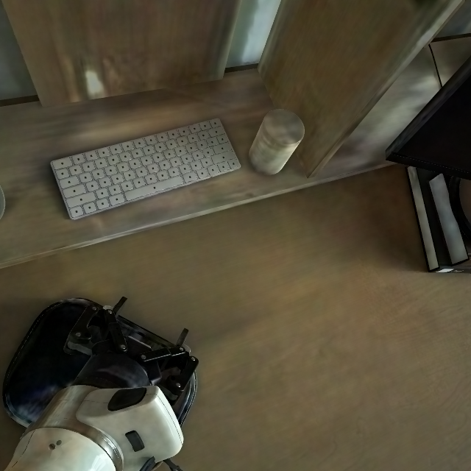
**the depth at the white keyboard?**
Close to 58.9 cm.

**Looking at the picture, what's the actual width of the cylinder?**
6.2 cm, roughly.

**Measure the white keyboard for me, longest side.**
It measures roughly 27.6 cm.

